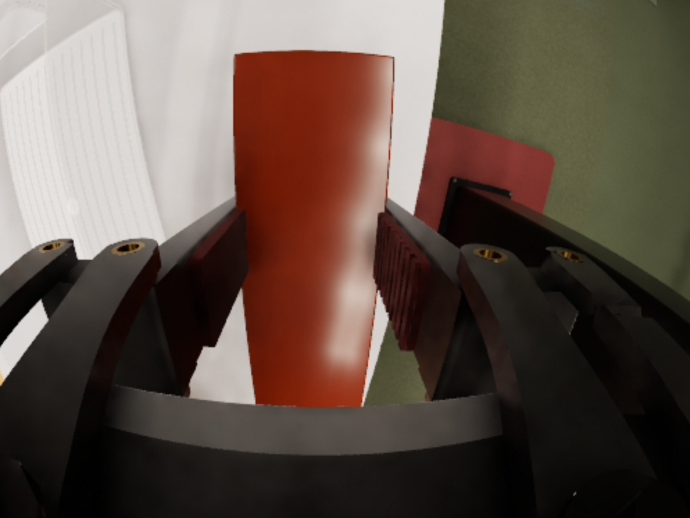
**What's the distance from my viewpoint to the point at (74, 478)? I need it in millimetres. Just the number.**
11

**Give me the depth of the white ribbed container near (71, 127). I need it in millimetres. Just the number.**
94

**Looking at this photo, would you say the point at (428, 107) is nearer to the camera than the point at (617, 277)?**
Yes.

